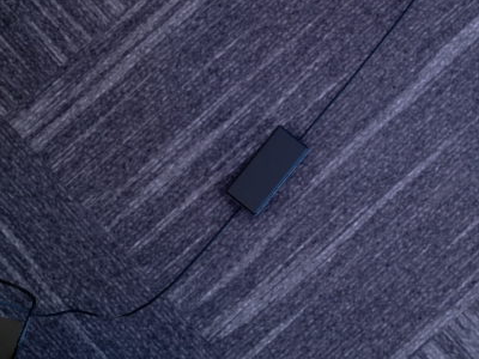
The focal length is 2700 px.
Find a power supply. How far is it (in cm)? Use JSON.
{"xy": [250, 199], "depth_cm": 353.3}
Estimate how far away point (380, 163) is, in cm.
358.0
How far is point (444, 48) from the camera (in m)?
3.605
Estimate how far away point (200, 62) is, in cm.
358.5
